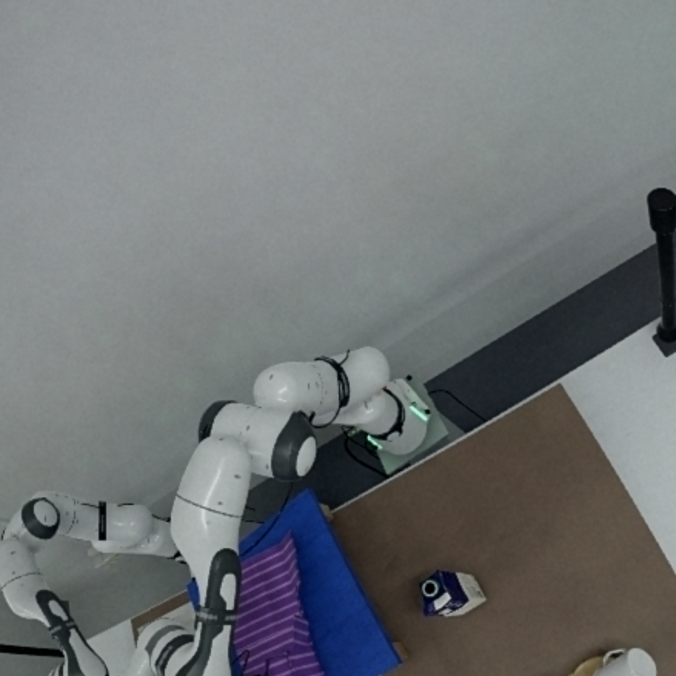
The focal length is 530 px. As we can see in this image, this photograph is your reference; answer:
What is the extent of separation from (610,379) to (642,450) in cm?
18.2

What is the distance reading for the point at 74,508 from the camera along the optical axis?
125.6 cm

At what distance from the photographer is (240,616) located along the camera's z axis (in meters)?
1.21

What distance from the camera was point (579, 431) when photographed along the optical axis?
3.486 feet

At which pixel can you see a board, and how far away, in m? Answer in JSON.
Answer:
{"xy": [354, 636], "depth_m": 1.033}

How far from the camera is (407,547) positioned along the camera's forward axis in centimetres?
116.8

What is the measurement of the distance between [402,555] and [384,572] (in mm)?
63

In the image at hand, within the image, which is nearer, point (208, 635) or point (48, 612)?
point (208, 635)

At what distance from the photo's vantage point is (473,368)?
6.965ft

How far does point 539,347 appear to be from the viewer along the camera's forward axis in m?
2.00

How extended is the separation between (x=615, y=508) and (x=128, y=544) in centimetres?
127.5

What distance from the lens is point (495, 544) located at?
1.06m

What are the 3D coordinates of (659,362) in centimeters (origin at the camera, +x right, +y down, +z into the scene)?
(70.8, 4.2, 102.4)

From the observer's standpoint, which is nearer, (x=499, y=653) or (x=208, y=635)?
(x=208, y=635)

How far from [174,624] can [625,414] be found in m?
0.98

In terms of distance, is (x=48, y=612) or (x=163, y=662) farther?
(x=48, y=612)

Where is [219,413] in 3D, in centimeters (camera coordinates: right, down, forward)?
(-20.4, 12.5, 89.1)

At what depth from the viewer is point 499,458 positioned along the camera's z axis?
1141 mm
